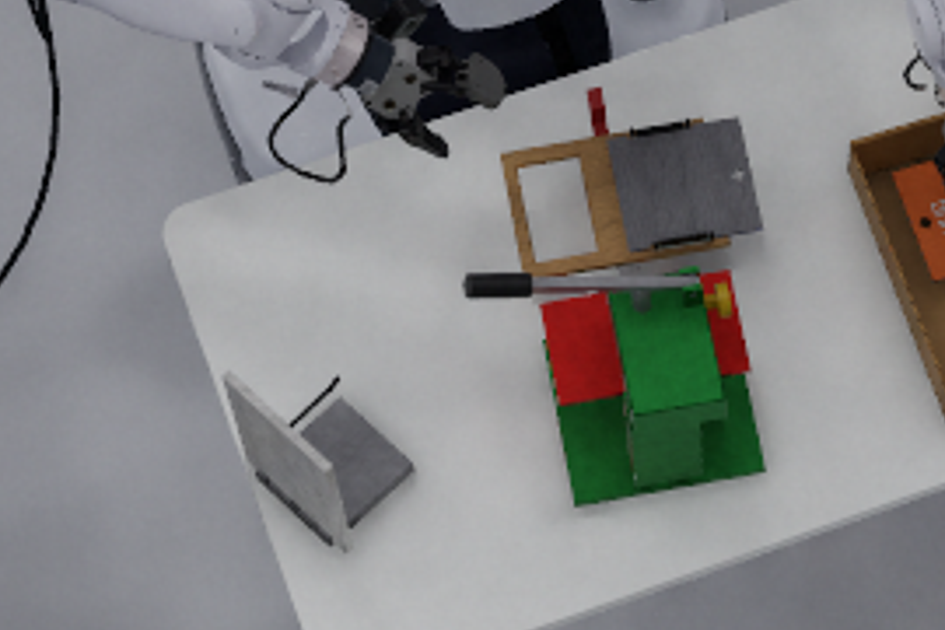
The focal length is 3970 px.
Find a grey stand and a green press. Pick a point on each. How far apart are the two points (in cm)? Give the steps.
Grey stand: pixel (330, 498), depth ≈ 393.2 cm
Green press: pixel (621, 404), depth ≈ 412.1 cm
Difference in the image plane ≈ 29.6 cm
Depth difference = 412.1 - 393.2 = 18.9 cm
Straight-line distance = sqrt(difference in the image plane^2 + depth difference^2) = sqrt(29.6^2 + 18.9^2) = 35.1 cm
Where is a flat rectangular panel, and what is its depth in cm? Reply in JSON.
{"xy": [656, 197], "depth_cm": 415.0}
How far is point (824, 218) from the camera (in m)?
4.228
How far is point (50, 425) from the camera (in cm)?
489.0
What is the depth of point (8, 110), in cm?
509.1
